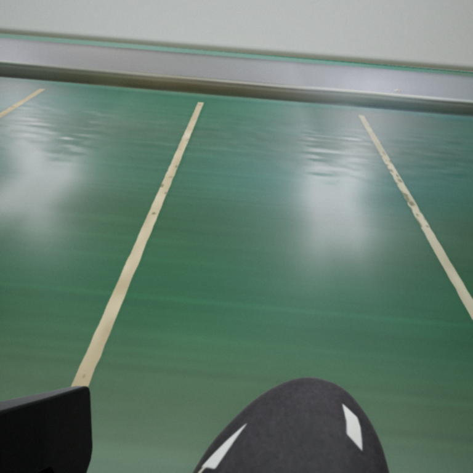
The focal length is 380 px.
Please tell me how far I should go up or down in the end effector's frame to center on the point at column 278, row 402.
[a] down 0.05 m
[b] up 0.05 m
[a] down 0.05 m
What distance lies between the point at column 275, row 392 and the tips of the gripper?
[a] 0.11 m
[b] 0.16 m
[a] 0.11 m
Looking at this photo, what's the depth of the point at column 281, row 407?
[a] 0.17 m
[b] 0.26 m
[a] 0.17 m
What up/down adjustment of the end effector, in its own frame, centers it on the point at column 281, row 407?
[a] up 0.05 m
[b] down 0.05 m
[b] down 0.05 m
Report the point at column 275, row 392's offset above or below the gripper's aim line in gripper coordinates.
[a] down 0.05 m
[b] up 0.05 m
[a] down 0.05 m
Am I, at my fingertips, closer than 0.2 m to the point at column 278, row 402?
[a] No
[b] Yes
[b] Yes
